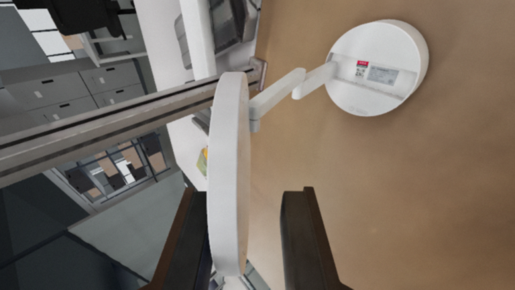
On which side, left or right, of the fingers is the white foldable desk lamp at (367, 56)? right
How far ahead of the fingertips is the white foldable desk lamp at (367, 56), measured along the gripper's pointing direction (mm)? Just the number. 195
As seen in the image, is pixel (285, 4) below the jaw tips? no
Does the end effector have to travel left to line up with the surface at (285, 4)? no
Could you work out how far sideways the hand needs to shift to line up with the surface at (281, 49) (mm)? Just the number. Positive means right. 51
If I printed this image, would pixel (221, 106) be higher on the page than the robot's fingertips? yes
